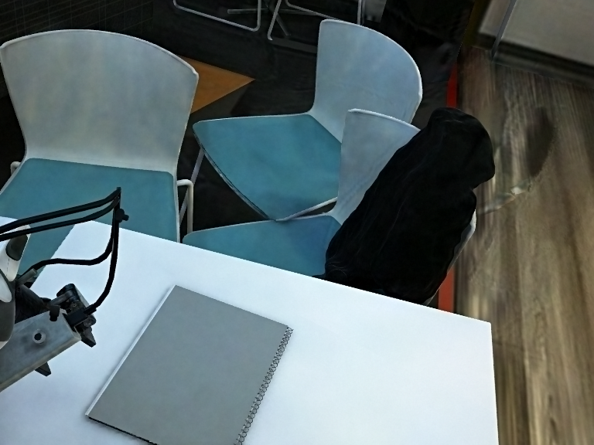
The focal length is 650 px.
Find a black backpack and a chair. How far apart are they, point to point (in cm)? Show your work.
Black backpack: at (452, 158), depth ≈ 129.3 cm
Chair: at (281, 186), depth ≈ 177.3 cm
Gap in the image plane ≈ 35.0 cm
Depth gap = 177.3 − 129.3 = 48.0 cm
Distance = √(gap in the image plane² + depth gap²) = √(35.0² + 48.0²) = 59.4 cm
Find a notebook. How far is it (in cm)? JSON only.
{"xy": [201, 355], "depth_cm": 98.1}
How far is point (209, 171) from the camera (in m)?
2.526
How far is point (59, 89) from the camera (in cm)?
162.5
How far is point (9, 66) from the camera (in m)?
1.534
